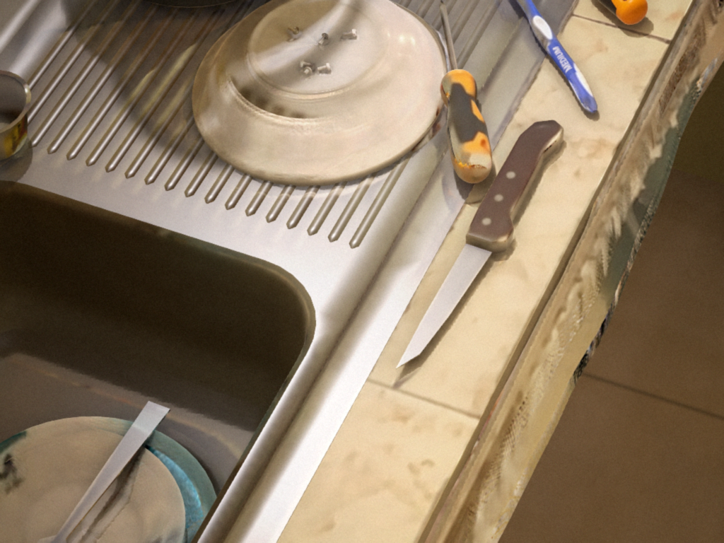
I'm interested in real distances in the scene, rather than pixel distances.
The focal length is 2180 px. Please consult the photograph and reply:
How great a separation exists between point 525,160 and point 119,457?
396 mm

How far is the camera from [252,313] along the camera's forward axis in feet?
5.73

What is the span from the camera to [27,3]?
1.90m

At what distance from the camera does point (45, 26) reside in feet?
6.21

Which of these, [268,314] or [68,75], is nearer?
[268,314]

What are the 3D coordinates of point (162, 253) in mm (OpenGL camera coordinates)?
(-160, 14, -1745)

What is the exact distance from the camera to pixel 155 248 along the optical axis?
68.68 inches

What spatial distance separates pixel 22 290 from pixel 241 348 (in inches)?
8.13

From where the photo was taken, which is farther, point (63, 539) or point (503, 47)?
point (503, 47)

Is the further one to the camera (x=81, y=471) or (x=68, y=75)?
(x=68, y=75)

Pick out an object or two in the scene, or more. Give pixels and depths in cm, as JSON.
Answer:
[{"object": "brown handled knife", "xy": [500, 206], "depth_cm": 169.8}, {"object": "orange black screwdriver", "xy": [472, 136], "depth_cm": 171.7}]

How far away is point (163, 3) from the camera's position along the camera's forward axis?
1888mm

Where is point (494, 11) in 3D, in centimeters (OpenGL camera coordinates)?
(11.4, 22.3, -187.2)

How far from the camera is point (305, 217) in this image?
1.73 metres

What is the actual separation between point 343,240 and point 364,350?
12.2 cm

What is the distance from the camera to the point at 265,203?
1.75 meters

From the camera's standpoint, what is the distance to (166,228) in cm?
173.4

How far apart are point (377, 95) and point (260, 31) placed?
121 millimetres
